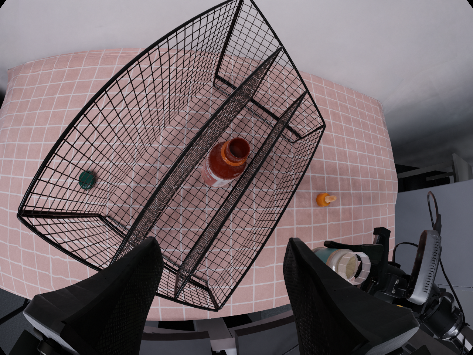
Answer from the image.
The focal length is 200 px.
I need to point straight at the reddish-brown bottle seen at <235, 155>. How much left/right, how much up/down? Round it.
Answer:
right: 1 centimetre, up: 2 centimetres
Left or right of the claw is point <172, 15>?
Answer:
left
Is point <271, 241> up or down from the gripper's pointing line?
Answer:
down
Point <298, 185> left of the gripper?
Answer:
no
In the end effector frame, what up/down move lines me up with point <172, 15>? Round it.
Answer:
up: 28 centimetres
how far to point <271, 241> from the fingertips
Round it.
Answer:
32 centimetres
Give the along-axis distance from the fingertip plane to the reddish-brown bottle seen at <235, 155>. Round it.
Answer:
14 centimetres
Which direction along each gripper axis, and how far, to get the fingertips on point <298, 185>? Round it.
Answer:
right: 10 centimetres, down: 4 centimetres, forward: 19 centimetres
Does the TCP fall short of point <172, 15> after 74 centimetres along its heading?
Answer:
no
